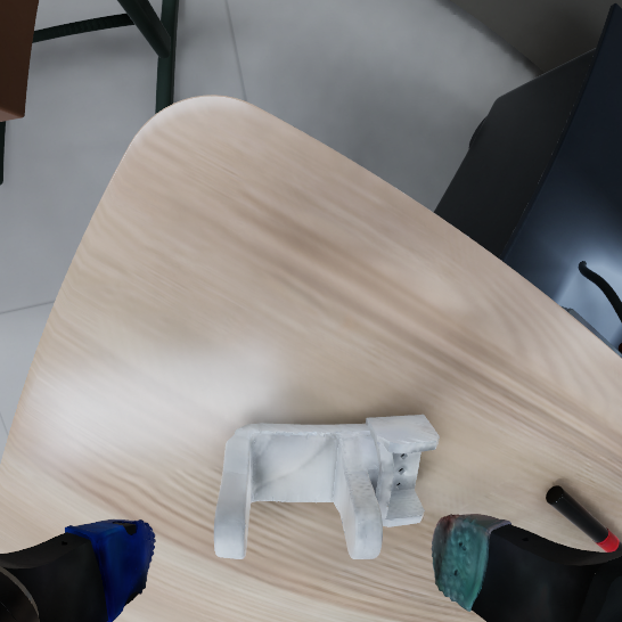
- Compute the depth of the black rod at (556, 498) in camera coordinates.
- Around 19.4 centimeters
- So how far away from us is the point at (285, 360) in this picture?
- Around 17.5 centimeters
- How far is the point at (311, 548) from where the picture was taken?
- Around 19.7 centimeters
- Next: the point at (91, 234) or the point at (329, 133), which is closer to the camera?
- The point at (91, 234)
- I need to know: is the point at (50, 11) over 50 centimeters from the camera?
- Yes
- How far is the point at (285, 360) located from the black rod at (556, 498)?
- Around 16.8 centimeters
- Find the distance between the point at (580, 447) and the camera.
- Around 20.0 centimeters
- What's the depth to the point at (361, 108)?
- Around 83.1 centimeters
